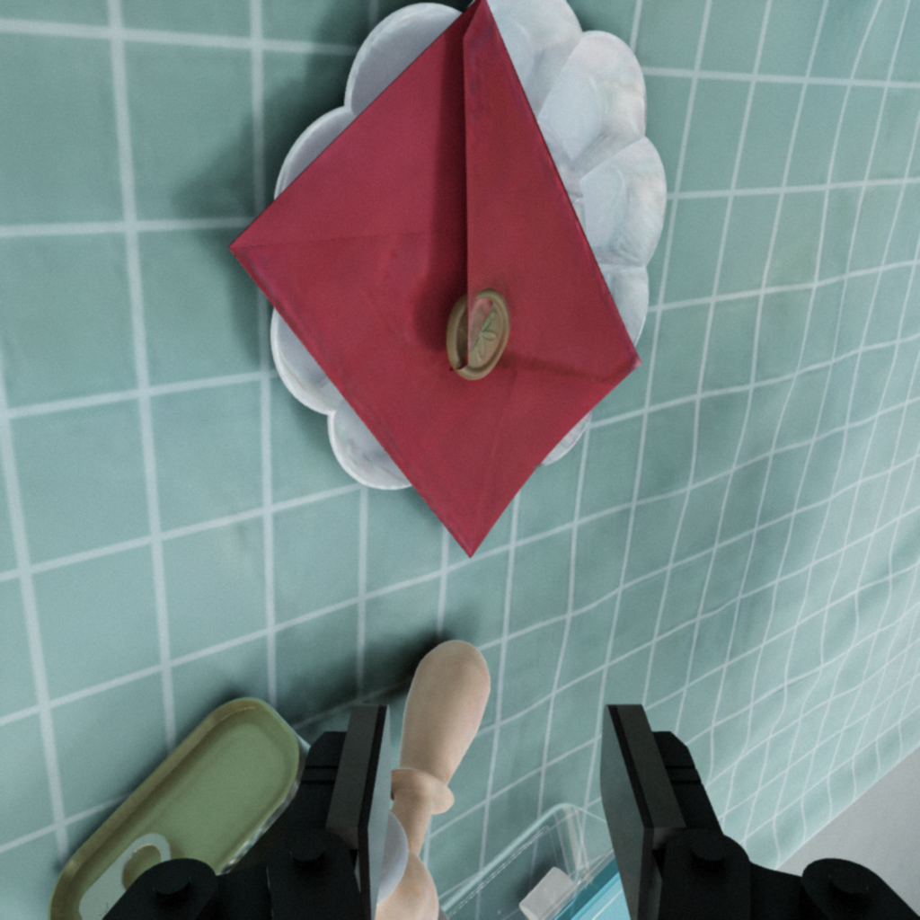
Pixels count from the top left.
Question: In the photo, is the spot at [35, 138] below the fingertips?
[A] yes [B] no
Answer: B

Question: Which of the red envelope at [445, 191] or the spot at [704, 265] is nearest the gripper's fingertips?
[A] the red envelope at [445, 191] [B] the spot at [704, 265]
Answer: A

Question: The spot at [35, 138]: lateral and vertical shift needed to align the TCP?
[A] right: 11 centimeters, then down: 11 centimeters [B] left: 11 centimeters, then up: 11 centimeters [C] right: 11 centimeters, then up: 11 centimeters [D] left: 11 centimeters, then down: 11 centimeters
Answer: B

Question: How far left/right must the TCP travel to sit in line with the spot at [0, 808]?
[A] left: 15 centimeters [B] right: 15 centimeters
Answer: A

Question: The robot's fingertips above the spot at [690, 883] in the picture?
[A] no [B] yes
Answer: B

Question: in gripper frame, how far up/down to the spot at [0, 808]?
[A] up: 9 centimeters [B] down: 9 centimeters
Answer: B

